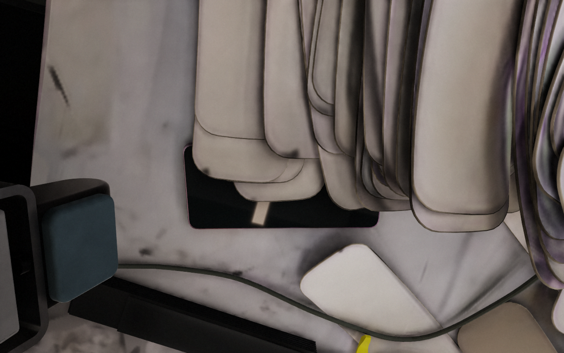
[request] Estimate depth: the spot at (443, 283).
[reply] 38.9 cm
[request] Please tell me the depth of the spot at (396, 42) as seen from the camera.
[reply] 26.4 cm
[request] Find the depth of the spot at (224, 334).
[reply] 38.0 cm
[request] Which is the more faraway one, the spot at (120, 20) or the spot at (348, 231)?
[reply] the spot at (348, 231)
